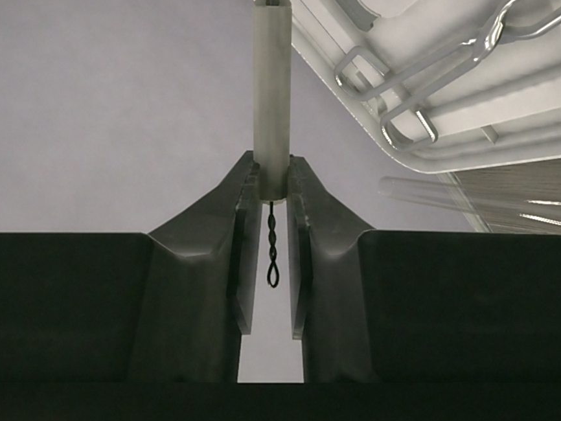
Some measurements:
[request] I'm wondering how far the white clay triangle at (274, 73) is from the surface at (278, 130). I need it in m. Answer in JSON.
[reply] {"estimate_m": 0.016}
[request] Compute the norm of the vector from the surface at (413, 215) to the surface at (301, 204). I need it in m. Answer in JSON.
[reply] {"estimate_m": 0.319}
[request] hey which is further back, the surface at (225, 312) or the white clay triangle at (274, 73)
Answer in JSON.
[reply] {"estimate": "white clay triangle at (274, 73)"}
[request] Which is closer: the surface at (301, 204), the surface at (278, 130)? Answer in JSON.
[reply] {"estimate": "surface at (301, 204)"}
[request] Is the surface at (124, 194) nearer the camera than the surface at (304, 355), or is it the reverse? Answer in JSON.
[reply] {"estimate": "surface at (304, 355)"}
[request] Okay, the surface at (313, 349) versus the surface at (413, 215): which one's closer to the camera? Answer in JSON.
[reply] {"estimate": "surface at (313, 349)"}
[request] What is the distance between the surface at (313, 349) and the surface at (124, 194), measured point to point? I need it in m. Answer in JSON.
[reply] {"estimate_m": 0.240}
